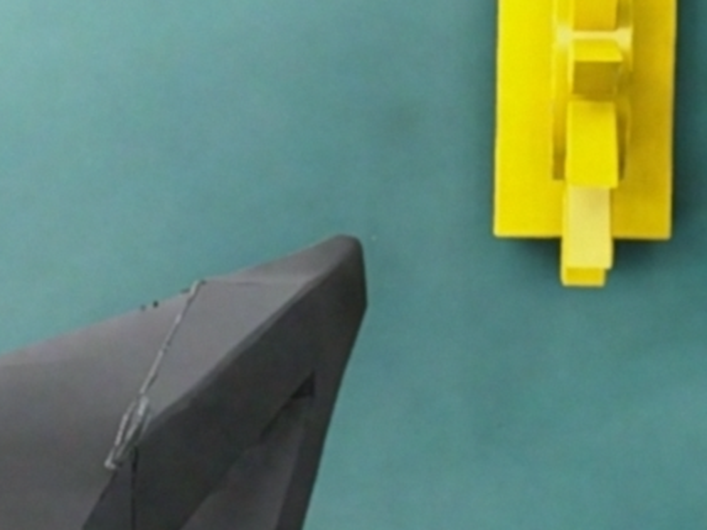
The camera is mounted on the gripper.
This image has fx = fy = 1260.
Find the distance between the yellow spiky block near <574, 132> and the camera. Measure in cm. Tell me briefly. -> It's 15.5 centimeters away.
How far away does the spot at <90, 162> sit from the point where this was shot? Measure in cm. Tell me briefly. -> 21.1 centimeters or so.
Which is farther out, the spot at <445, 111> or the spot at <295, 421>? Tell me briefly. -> The spot at <445, 111> sits farther back.
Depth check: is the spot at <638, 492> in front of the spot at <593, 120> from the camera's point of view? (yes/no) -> No
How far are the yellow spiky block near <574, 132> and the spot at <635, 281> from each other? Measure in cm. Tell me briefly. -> It comes to 5.3 centimeters.
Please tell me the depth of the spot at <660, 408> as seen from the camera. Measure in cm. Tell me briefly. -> It's 20.1 centimeters away.
